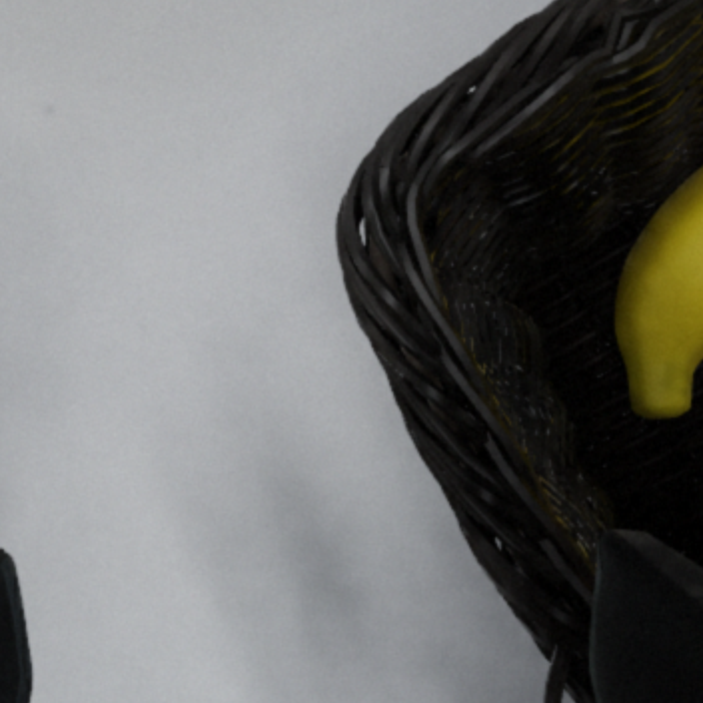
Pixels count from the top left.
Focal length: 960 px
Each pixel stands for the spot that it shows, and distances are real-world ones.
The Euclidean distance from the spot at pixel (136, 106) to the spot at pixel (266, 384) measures 8.2 centimeters.
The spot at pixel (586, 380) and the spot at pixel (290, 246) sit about 8.2 centimeters from each other.
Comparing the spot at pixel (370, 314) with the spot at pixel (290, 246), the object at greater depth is the spot at pixel (290, 246).
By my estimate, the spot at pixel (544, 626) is 15.7 centimeters from the camera.
